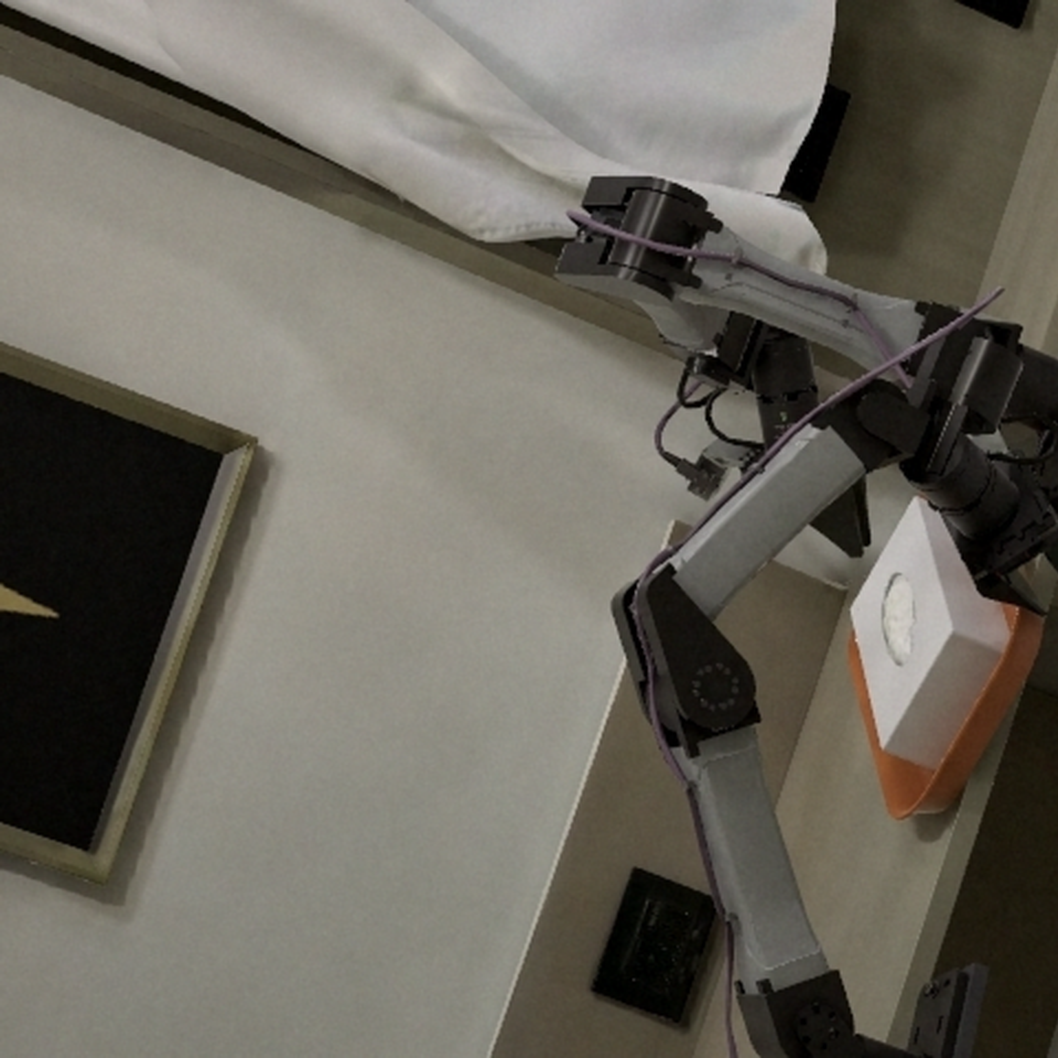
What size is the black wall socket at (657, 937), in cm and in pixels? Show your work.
Real size ~ 12.3 cm
Endpoints: (634, 1007), (677, 881)
Apparent size = sqrt((677 - 634)**2 + (1007 - 881)**2) = 133 px
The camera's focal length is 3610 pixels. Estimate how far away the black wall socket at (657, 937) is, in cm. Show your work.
Distance from the camera = focal length * real size / apparent size = 3610 * 12.3 / 133 = 333.9 cm
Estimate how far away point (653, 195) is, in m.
2.953
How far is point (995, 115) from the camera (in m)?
3.572
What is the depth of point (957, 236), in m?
3.542
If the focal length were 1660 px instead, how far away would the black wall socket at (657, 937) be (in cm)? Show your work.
Distance from the camera = focal length * real size / apparent size = 1660 * 12.3 / 133 = 153.5 cm
